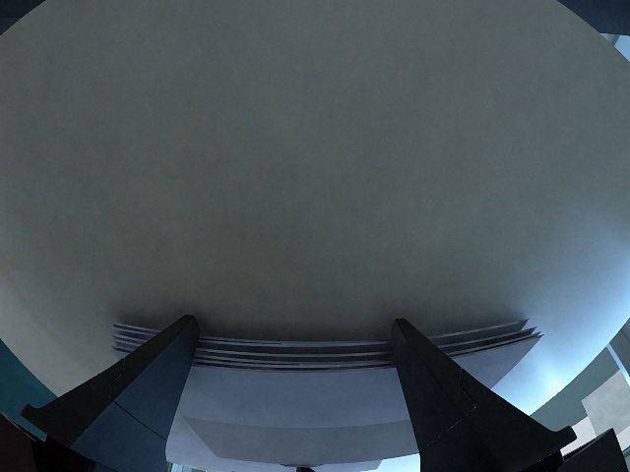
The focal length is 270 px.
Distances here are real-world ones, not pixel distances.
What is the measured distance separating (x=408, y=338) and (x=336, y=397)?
5.5 centimetres

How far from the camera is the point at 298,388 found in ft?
0.350

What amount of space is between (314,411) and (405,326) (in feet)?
0.256

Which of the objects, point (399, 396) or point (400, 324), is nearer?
point (400, 324)

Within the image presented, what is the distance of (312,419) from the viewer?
0.449 feet

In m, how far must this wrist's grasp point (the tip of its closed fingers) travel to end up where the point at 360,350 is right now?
0.031

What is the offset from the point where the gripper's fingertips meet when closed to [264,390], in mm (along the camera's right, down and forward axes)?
(-14, 35, 5)

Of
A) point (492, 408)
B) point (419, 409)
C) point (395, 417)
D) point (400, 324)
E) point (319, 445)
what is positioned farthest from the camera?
point (319, 445)

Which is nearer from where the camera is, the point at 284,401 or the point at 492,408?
the point at 492,408

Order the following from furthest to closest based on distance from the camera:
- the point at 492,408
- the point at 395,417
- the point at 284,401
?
the point at 395,417 → the point at 284,401 → the point at 492,408

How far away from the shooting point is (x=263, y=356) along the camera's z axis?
101 millimetres

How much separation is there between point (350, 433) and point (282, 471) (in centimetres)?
30.1

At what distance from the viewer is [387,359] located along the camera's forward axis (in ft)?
0.336

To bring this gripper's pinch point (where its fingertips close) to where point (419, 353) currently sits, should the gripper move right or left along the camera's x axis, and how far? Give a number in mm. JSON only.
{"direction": "right", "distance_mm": 43}

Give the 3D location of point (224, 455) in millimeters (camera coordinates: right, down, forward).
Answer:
(-84, 205, 186)

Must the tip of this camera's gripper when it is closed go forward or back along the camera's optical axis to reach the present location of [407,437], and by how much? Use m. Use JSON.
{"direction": "forward", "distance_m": 0.062}

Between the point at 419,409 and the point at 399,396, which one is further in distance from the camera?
the point at 399,396

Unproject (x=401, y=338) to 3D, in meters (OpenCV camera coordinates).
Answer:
(0.032, 0.038, 0.091)

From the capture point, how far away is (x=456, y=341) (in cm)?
10.8

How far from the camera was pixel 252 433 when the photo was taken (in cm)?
15.6

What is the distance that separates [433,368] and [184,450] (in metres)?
0.421

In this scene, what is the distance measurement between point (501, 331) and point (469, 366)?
0.025 m

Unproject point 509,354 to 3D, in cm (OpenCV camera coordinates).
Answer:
(9.7, 5.9, 10.2)

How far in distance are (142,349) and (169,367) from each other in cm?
1.2

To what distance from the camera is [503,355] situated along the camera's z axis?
0.102 m

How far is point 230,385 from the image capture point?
0.350ft

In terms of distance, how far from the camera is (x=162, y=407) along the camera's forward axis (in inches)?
2.81
